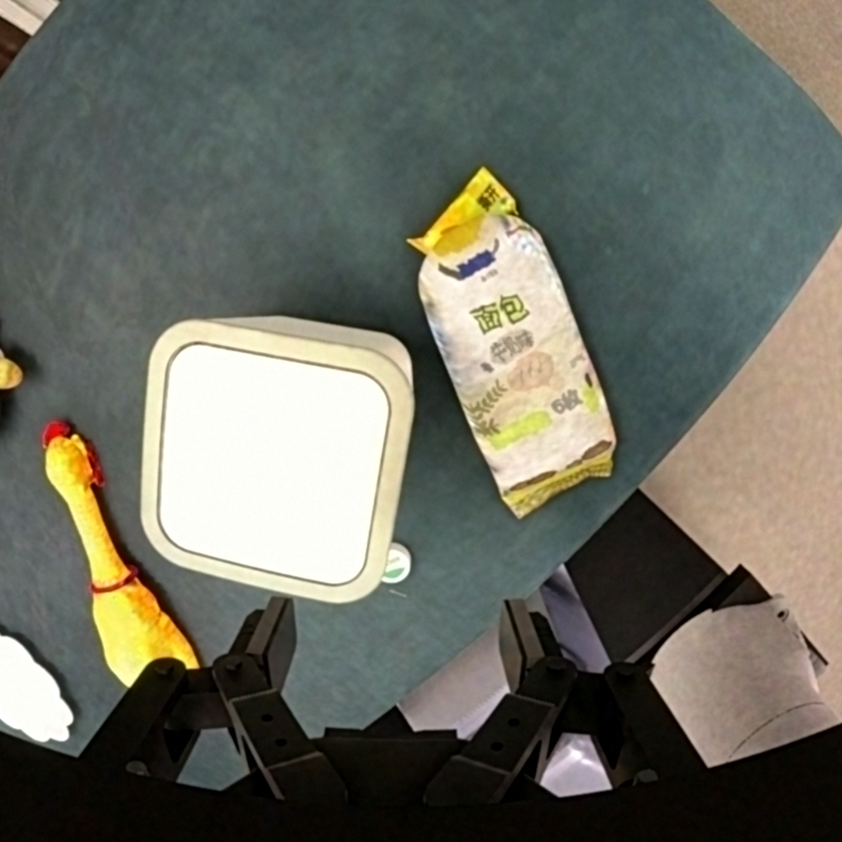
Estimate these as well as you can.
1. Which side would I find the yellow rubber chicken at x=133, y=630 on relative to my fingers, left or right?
left
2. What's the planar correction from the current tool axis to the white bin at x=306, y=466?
left 47 mm, up 26 mm
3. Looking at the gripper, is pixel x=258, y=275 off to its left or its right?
left
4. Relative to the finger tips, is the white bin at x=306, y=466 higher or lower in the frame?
higher
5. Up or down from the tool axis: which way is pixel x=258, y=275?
up
